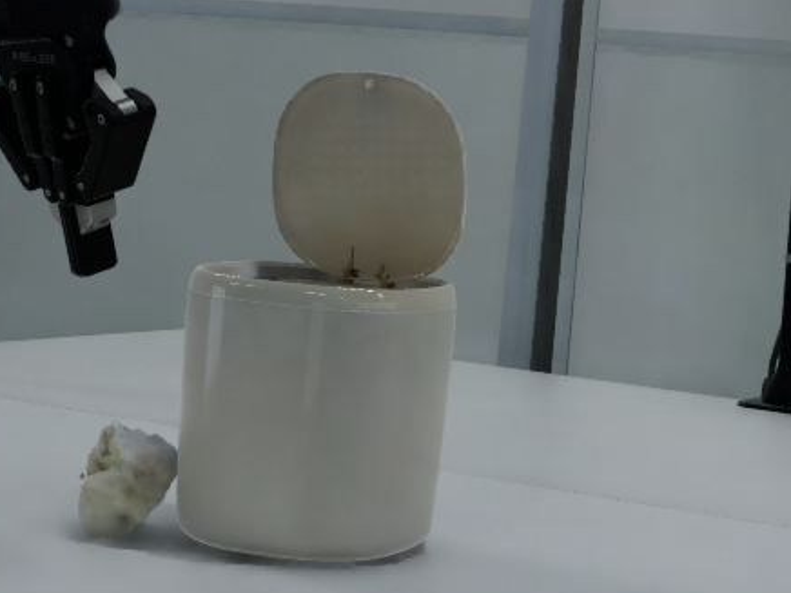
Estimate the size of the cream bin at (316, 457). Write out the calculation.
Physical span ≈ 26.8 cm
Edges: (298, 560), (343, 71)
Span in the image = √((343 - 298)² + (560 - 71)²) = 491 px
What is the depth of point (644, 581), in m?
1.275
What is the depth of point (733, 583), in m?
1.290
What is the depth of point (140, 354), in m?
2.101
